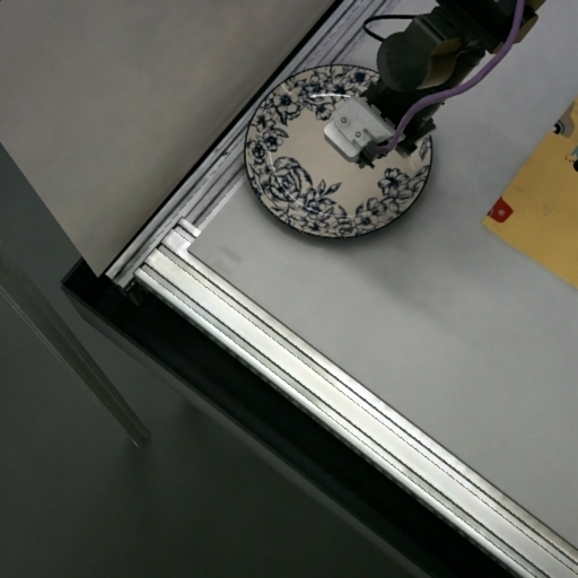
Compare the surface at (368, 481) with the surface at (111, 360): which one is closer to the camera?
surface at (368, 481)
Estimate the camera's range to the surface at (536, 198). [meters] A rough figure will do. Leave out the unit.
1.6
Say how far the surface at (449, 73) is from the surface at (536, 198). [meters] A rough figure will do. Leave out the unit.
0.3
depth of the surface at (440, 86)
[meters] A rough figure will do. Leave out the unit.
1.4
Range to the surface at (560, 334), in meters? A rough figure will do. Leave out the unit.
1.5
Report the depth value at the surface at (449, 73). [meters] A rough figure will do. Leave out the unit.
1.3
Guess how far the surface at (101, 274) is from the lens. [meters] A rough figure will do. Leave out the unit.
1.7
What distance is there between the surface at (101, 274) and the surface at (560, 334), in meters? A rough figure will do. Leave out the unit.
0.6
